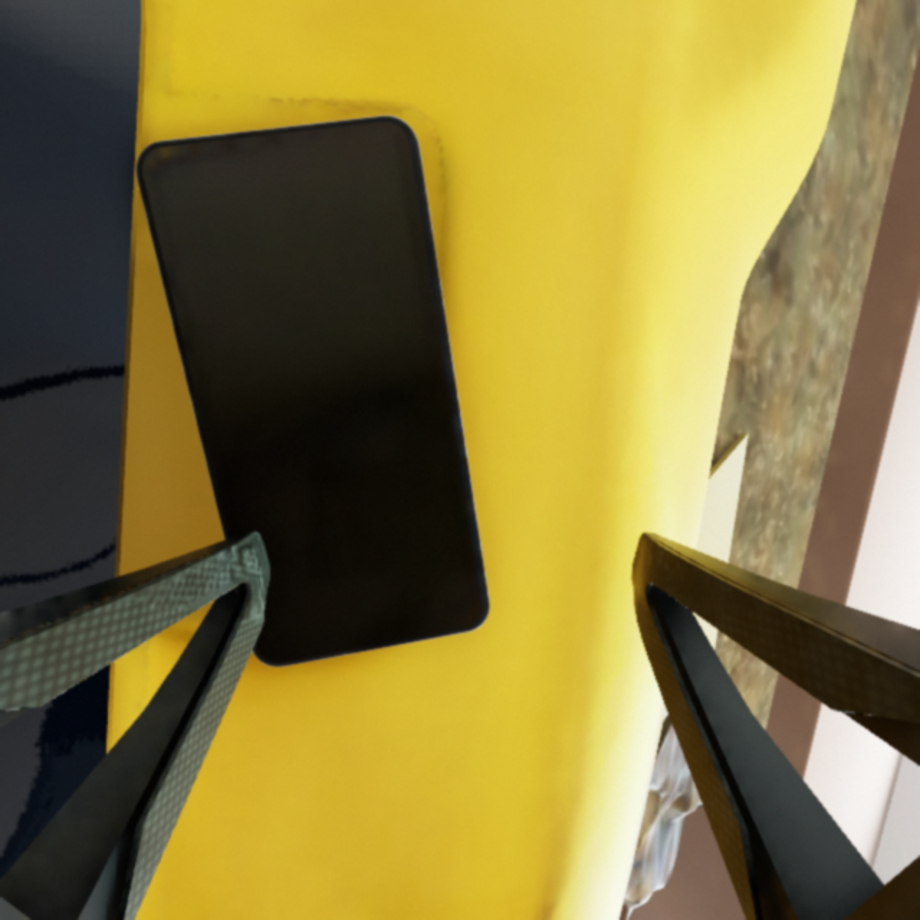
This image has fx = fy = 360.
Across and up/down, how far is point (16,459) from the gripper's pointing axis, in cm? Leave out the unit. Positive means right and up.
(-11.8, 1.7)

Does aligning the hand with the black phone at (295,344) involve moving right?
No

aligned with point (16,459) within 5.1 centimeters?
No

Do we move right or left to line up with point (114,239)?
left

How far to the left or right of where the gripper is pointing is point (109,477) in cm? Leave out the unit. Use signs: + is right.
-10.2

